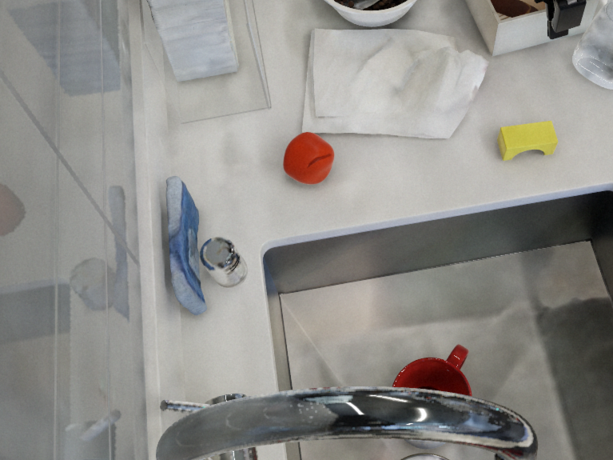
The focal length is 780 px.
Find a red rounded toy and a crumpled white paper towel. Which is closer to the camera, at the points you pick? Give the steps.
Red rounded toy: at (310, 167), depth ~ 85.3 cm
Crumpled white paper towel: at (348, 70), depth ~ 95.6 cm
Depths: 85.3 < 95.6
Answer: red rounded toy
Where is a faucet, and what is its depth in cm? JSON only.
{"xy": [373, 405], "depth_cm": 39.3}
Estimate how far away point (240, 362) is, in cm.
79.4
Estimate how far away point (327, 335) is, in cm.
98.2
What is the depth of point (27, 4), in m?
0.539
